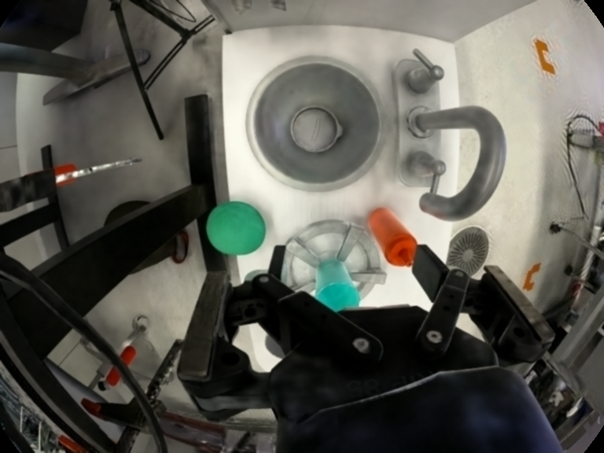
The actual distance between the point at (358, 24) and the ketchup bottle located at (386, 220) is close to 238 millimetres.
Looking at the grey faucet located at (469, 116) and the green ball located at (226, 225), the one further back is the green ball.
In camera coordinates, the faucet handle located at (425, 160) has a depth of 238 millimetres.
Going straight from the green ball located at (226, 225) to the faucet handle located at (425, 160) covers 221 millimetres.
